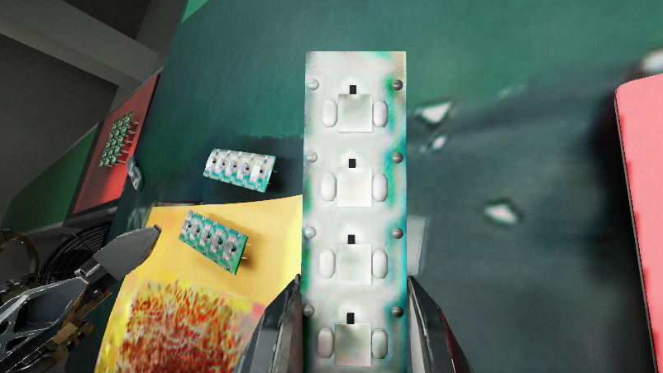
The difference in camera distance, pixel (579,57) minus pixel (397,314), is 3 inches.
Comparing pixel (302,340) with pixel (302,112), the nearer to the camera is pixel (302,340).
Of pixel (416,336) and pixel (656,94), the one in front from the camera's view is pixel (416,336).
